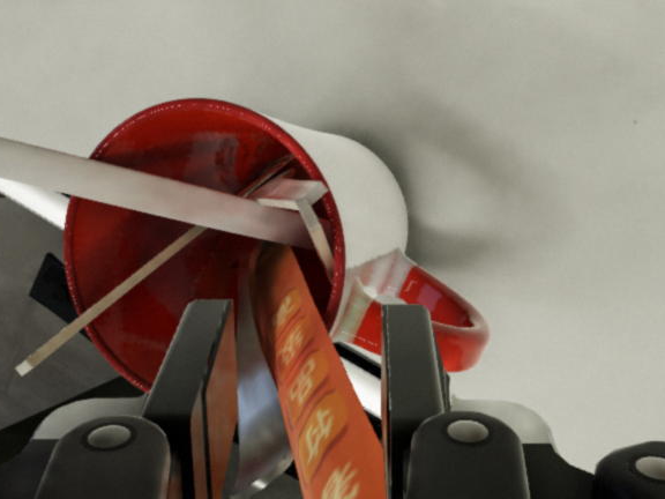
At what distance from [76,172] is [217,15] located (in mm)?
137

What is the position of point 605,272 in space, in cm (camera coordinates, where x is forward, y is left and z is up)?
(31.7, -10.4, -0.9)

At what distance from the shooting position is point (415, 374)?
0.108m

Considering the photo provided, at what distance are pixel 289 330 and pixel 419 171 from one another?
0.118 m

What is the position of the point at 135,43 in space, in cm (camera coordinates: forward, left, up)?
(37.1, 8.6, 9.0)

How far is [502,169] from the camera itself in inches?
12.83

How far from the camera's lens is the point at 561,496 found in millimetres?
88

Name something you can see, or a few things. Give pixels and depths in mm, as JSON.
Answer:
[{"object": "utensil", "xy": [314, 226], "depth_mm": 196}, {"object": "white stirrer", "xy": [46, 176], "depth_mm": 241}]

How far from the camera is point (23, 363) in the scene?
0.764 feet

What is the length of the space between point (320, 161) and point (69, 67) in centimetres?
19.2

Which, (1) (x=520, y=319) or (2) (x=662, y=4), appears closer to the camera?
(2) (x=662, y=4)

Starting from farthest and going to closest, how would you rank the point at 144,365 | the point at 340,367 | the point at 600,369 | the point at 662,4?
the point at 600,369 → the point at 662,4 → the point at 144,365 → the point at 340,367

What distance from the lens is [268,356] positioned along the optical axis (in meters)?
0.254

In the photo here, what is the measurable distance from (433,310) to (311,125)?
96mm

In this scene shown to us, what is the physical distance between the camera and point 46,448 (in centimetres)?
9.7

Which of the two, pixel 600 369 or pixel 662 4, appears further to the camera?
pixel 600 369

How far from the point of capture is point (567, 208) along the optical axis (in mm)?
320

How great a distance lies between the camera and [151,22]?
368mm
